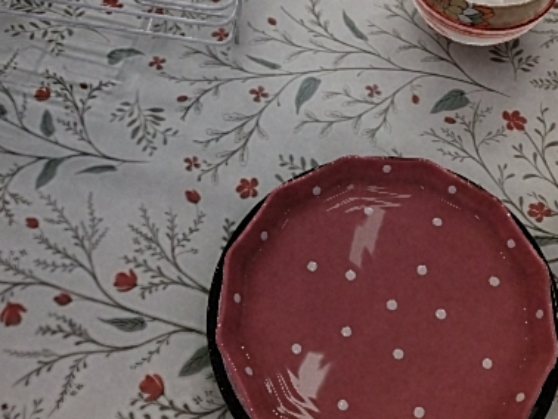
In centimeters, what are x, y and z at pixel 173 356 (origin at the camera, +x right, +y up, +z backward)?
(-6.8, -9.5, -46.9)

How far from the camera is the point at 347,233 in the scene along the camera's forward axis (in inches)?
17.60

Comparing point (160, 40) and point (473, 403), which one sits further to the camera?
point (160, 40)

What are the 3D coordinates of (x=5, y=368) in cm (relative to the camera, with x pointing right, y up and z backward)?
(-17.3, -10.1, -47.0)

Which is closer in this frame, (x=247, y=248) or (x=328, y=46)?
(x=247, y=248)

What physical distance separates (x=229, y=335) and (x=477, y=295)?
0.150 meters

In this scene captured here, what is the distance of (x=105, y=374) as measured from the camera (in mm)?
466

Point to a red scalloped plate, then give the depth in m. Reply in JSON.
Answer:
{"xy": [409, 326], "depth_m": 0.421}

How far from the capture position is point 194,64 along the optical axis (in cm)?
56.0

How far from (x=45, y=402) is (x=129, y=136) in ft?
0.633

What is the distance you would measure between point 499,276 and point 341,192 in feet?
0.366

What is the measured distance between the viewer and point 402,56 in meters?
0.558

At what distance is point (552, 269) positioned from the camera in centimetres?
48.5

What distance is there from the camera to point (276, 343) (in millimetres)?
419

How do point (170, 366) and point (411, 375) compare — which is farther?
point (170, 366)

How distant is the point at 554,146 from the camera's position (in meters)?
0.523

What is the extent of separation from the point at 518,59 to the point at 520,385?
0.273 metres

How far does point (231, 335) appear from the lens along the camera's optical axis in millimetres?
416
